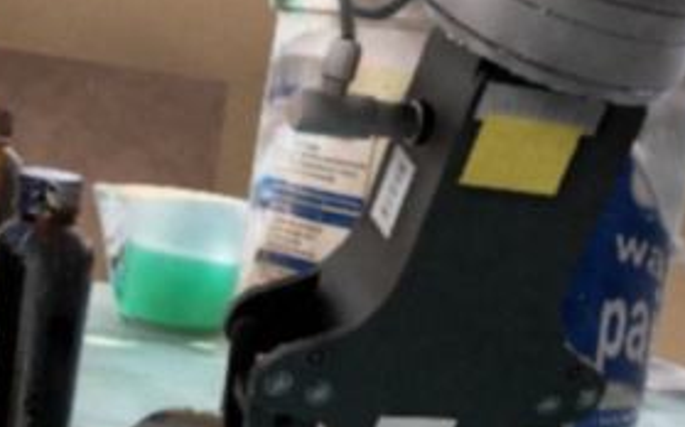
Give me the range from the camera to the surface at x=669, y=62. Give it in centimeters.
26.6

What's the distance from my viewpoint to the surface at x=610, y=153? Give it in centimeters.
29.1

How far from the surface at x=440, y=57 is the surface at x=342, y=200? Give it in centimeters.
26.8

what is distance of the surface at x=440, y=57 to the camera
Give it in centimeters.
28.4

